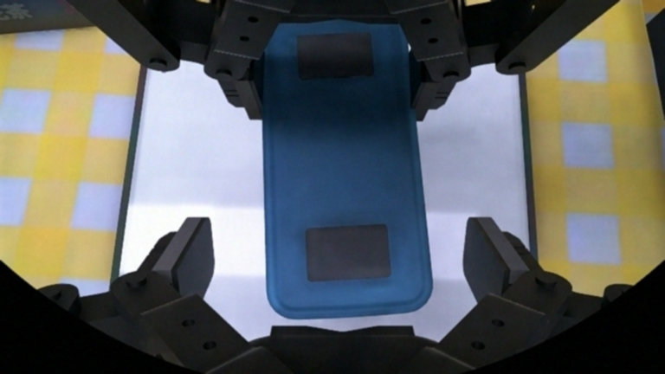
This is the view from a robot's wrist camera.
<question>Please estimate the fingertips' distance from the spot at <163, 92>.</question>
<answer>around 0.172 m</answer>
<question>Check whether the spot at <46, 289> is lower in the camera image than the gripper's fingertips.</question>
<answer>yes</answer>
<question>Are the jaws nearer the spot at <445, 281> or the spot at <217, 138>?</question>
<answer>the spot at <445, 281></answer>
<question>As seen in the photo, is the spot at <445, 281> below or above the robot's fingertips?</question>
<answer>below</answer>
